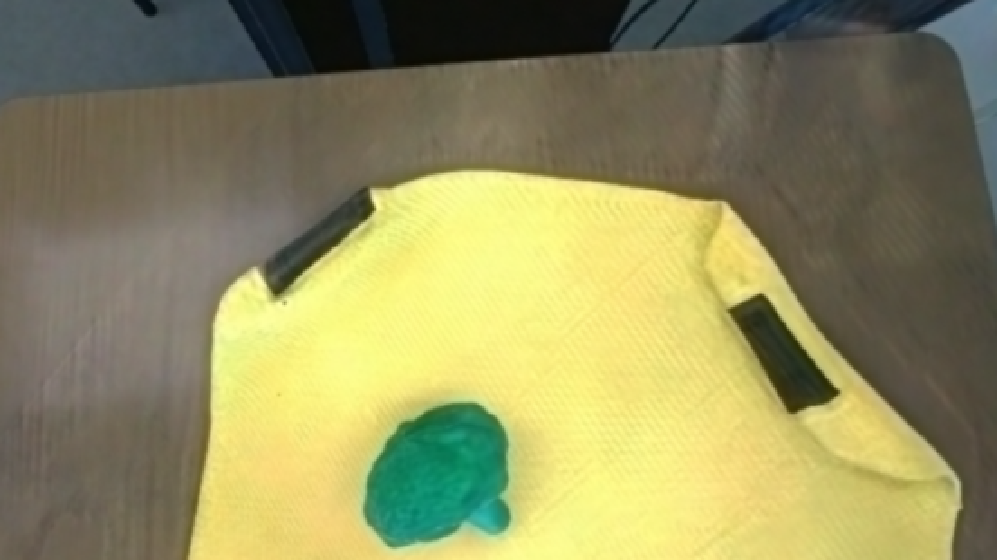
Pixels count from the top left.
**Question:** Is the green toy broccoli at 434,457 more than 2 centimetres wide, edge to edge?
**Answer:** Yes

**Question:** What's the camera's distance to the green toy broccoli at 434,457? (in cm)
**Answer:** Around 13 centimetres.

